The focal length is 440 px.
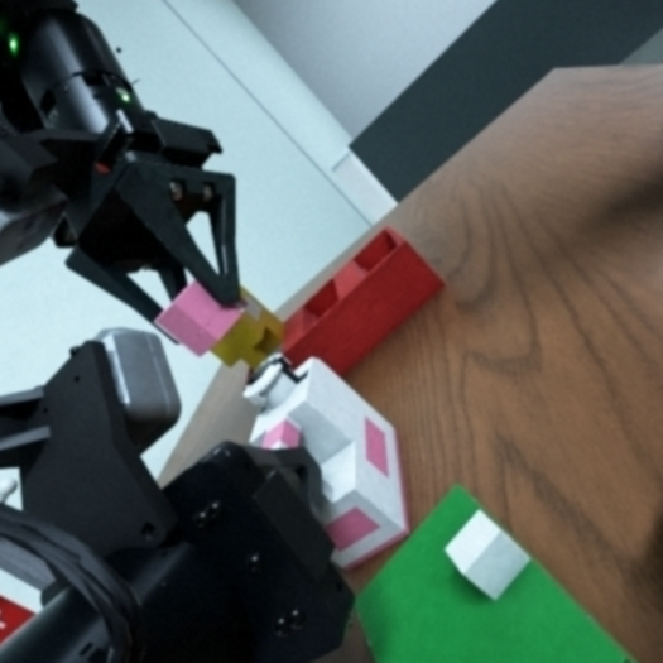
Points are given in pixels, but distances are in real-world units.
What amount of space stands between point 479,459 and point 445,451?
2.7cm

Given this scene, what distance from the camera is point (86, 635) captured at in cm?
10.8

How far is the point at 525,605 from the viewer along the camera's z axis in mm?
140

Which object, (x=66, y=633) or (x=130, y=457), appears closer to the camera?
(x=66, y=633)

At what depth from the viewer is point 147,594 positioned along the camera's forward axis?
0.121 meters

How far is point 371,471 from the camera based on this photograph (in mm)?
252

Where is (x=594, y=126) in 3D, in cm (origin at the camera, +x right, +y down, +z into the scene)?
(25.6, -20.0, 41.8)

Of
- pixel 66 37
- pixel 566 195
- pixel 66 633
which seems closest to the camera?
pixel 66 633

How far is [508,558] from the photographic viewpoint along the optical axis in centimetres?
14.6

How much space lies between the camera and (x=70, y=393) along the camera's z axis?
0.151 metres

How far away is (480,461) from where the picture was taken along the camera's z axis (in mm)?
240

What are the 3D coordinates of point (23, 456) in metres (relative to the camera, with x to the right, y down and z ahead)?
(-0.105, 0.042, 0.156)

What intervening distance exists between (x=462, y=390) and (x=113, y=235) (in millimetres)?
241

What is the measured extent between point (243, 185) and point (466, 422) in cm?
153.2

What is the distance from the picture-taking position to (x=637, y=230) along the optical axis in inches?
10.72

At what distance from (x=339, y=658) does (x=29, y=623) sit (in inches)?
6.23

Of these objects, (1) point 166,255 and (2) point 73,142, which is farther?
(1) point 166,255
